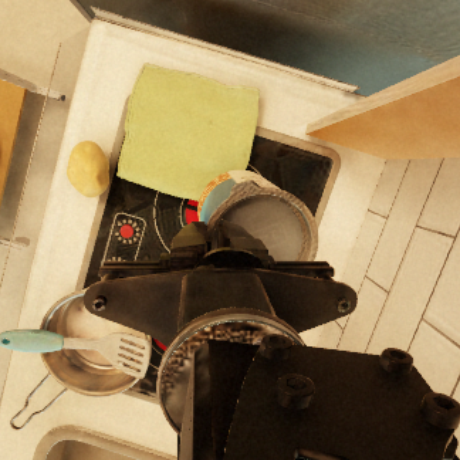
the yellow potato/the silver metal pot at <90, 364> closer to camera - the yellow potato
the yellow potato width across - 3.4 centimeters
Distance (the yellow potato at <91, 181>, the green cloth at <202, 132>) - 10.1 centimeters
the silver metal pot at <90, 364> to the grey spatula at <16, 338> straight line - 7.8 centimeters
depth at the grey spatula - 27.8 centimeters
